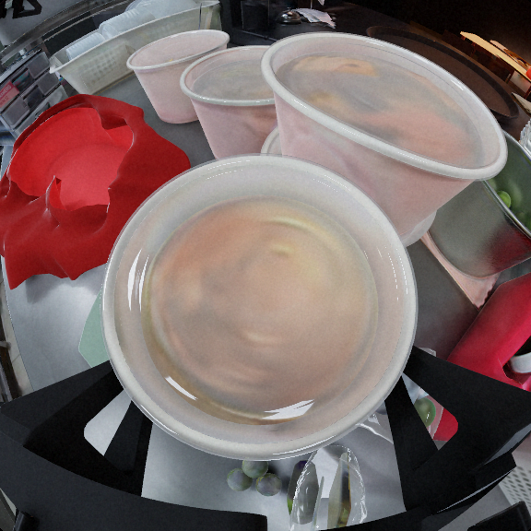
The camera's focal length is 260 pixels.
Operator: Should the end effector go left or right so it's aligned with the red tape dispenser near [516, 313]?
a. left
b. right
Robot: b. right
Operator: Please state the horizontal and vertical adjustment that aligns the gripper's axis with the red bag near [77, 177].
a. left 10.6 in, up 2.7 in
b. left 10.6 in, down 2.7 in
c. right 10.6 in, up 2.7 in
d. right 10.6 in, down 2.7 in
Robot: a. left 10.6 in, up 2.7 in
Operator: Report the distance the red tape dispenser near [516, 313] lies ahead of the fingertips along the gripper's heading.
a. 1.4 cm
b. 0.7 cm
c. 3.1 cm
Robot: c. 3.1 cm
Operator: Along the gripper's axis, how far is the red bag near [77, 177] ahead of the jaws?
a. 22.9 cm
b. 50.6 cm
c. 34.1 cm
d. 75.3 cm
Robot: a. 22.9 cm
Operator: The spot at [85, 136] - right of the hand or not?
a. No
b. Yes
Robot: a. No
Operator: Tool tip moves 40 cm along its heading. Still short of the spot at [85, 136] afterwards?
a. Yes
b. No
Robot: b. No
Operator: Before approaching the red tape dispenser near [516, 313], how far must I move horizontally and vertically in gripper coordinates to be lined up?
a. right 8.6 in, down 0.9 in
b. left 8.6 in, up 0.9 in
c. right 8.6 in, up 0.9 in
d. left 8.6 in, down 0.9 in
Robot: a. right 8.6 in, down 0.9 in
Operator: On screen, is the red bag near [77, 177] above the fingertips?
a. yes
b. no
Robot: a. yes
